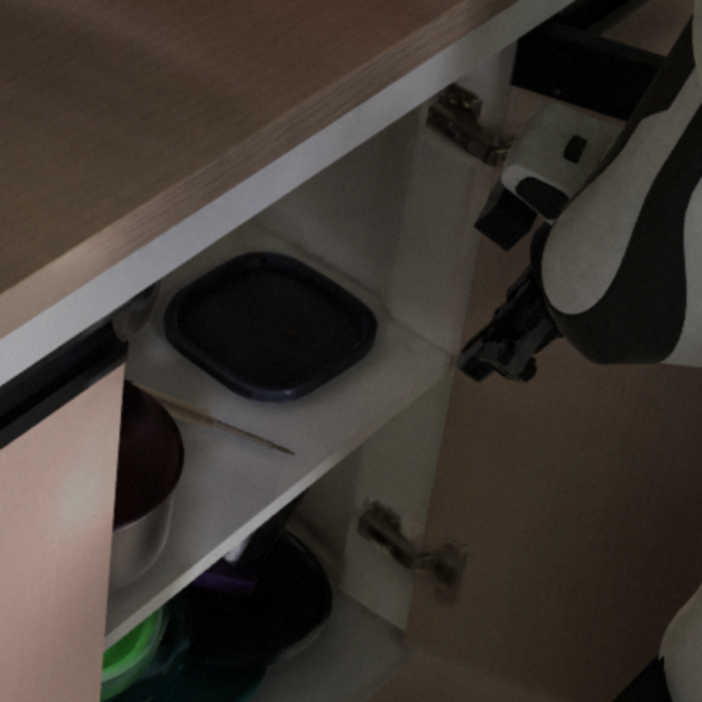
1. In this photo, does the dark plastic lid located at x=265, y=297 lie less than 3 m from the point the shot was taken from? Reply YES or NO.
YES
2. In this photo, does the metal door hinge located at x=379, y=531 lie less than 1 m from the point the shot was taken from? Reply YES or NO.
NO
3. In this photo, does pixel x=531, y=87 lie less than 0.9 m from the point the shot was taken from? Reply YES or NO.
NO
